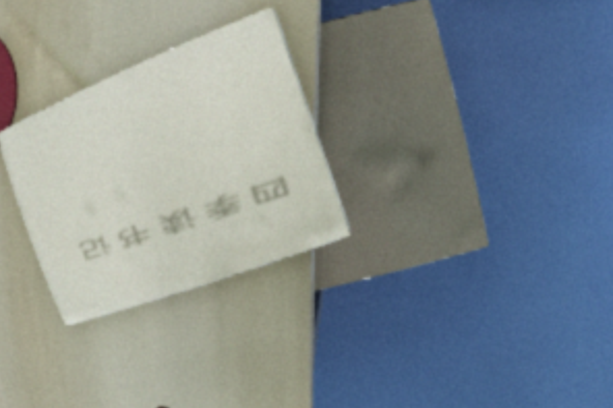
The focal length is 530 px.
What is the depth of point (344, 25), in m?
0.564
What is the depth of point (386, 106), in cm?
56.8
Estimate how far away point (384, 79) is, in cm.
56.7
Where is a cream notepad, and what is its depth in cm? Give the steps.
Pixel: (181, 214)
Endpoints: (132, 66), (207, 283)
Apparent size = sqrt((207 - 132)^2 + (283 - 66)^2) = 230 px
Actual size ≈ 12.5 cm
Depth = focal length * actual size / apparent size = 530 * 12.5 / 230 = 28.8 cm
